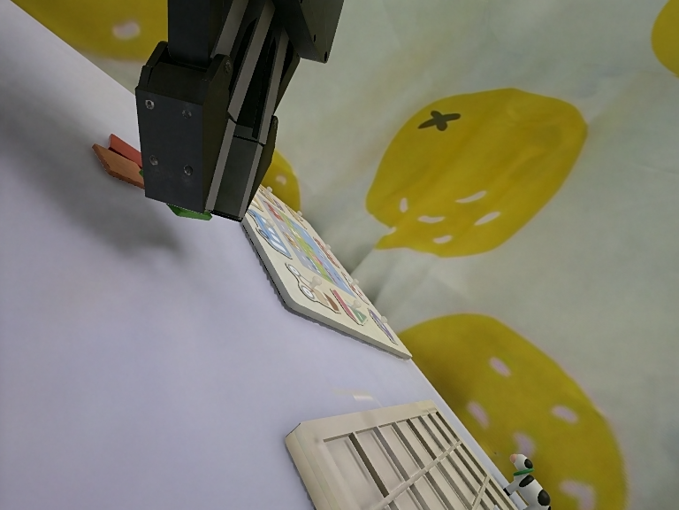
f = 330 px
Which is further into the scene, the orange square tile at x=106, y=157 or the spot at x=498, y=494?
(a) the spot at x=498, y=494 (b) the orange square tile at x=106, y=157
=> (a)
Depth to the spot at x=258, y=31, please.
(a) 5 inches (b) 7 inches
=> (a)
Which of the spot at x=324, y=433 and the spot at x=426, y=424 is at the greater distance from the camera?
(a) the spot at x=324, y=433 (b) the spot at x=426, y=424
=> (b)
closer to camera: the spot at x=213, y=197 or the spot at x=268, y=130?
(a) the spot at x=213, y=197 (b) the spot at x=268, y=130
=> (a)
